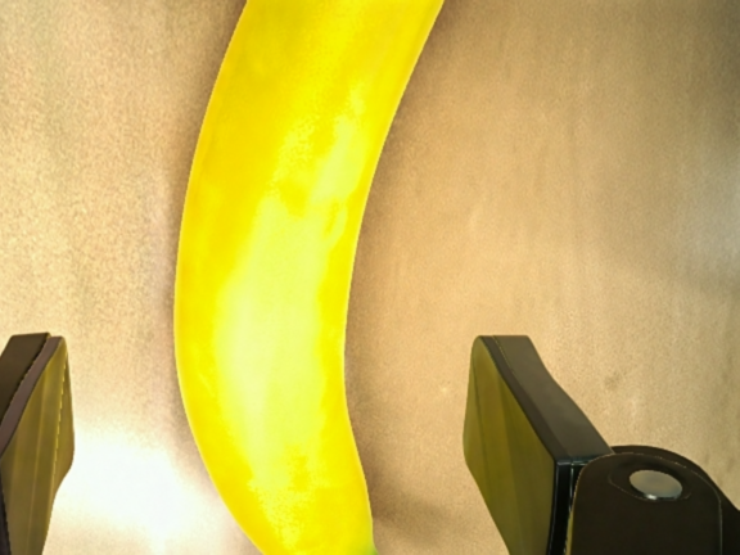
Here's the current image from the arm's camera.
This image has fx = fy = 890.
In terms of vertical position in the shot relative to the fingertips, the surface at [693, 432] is further down.
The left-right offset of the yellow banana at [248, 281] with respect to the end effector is 0.3 cm to the left.
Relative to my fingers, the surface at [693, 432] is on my right.
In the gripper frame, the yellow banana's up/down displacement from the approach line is 0.5 cm up.
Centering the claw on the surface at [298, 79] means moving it 0.5 cm to the right and 4.1 cm up.
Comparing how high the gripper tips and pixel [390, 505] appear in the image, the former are higher.
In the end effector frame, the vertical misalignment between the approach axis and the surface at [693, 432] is 4.8 cm down.
